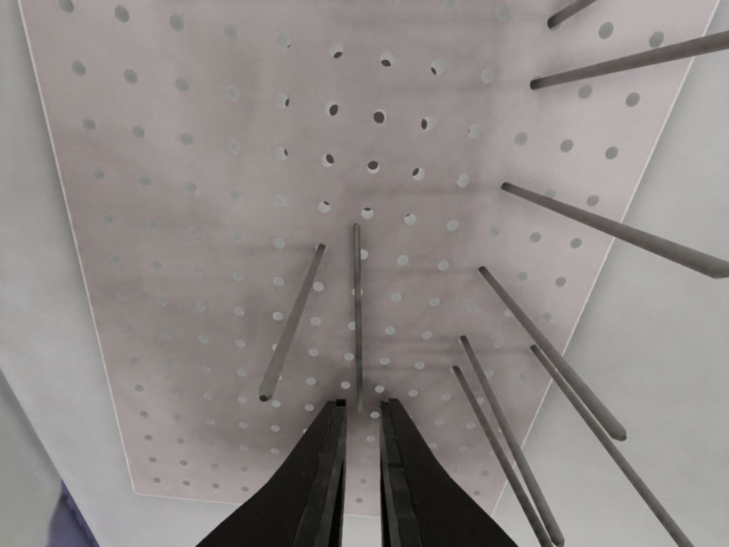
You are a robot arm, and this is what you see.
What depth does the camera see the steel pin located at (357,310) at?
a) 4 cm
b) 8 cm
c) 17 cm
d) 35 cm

b

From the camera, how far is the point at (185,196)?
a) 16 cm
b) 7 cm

b

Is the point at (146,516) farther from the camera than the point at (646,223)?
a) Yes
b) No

a

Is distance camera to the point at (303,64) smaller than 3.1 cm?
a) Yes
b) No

b

